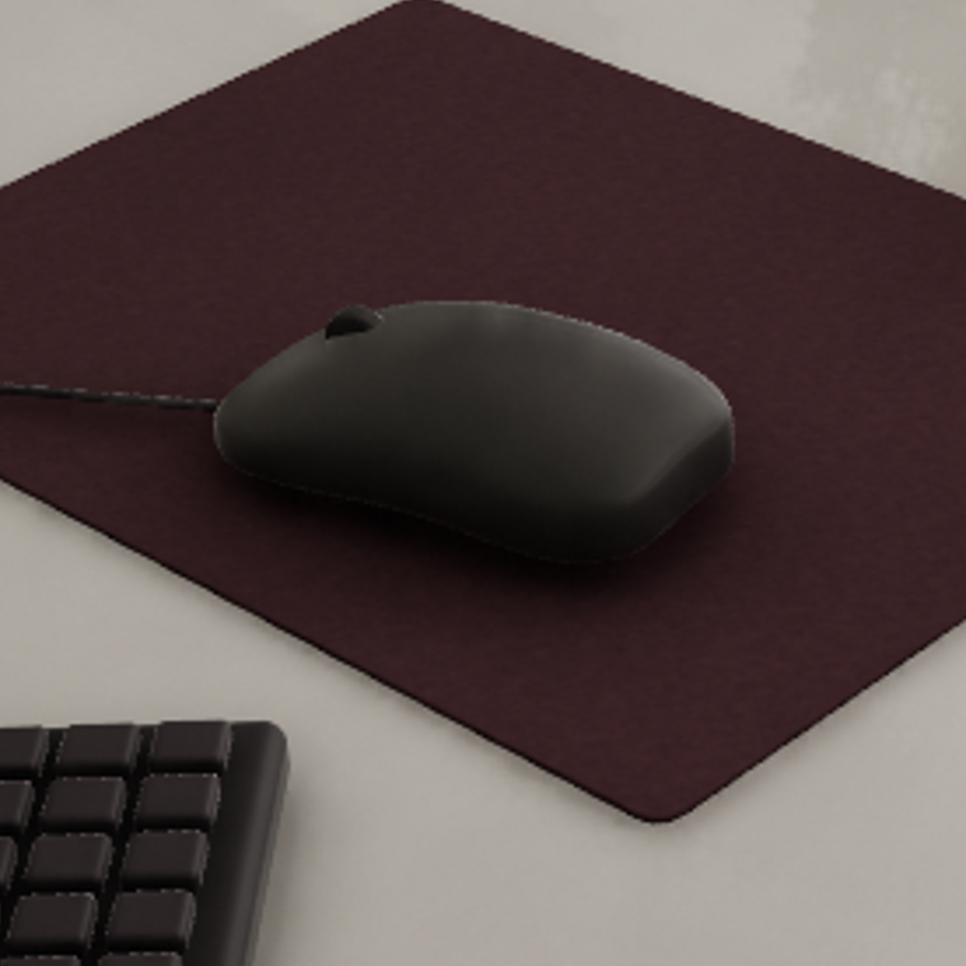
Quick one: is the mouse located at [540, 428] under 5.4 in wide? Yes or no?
yes
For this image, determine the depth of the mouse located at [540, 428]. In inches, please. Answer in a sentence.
From the look of it, the mouse located at [540, 428] is 33.2 in from the camera.
